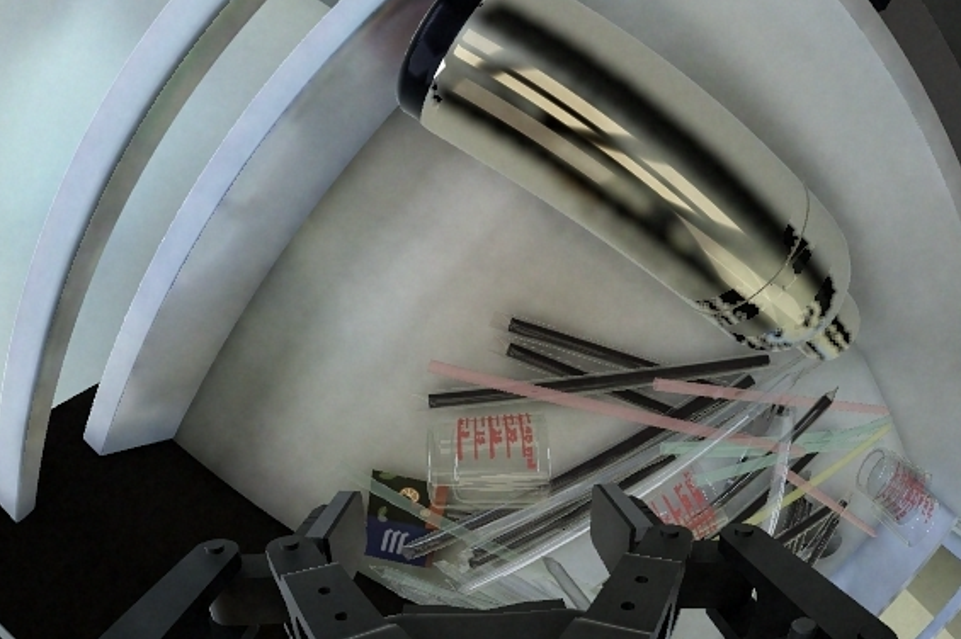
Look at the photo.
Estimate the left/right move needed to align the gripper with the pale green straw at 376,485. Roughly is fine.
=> 5 cm to the left
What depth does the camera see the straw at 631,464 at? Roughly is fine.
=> 21 cm
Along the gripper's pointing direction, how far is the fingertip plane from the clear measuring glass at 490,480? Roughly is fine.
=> 4 cm
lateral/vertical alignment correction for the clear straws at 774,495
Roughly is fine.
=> 16 cm to the right, 3 cm down
